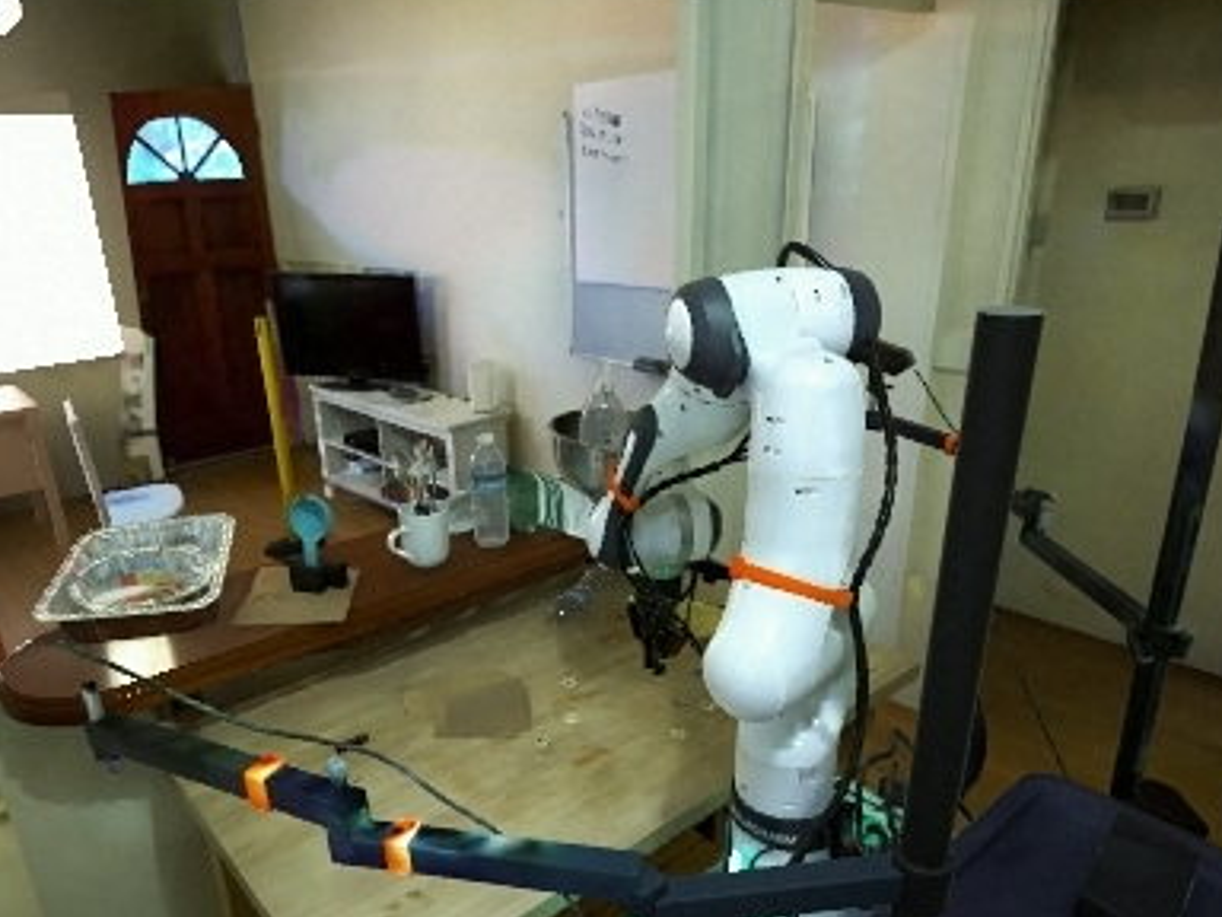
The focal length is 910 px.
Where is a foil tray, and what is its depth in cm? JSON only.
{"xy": [221, 526], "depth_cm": 157.6}
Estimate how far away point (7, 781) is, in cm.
138.0
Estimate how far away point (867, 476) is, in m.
3.035
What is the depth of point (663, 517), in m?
1.212
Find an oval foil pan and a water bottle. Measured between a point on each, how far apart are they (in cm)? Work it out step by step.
Oval foil pan: pixel (112, 561), depth ≈ 150.3 cm
Water bottle: pixel (491, 536), depth ≈ 161.5 cm
Offset across the image ≈ 61.6 cm
Depth offset = 161.5 − 150.3 = 11.2 cm
Straight-line distance = √(offset across the image² + depth offset²) = √(61.6² + 11.2²) = 62.6 cm
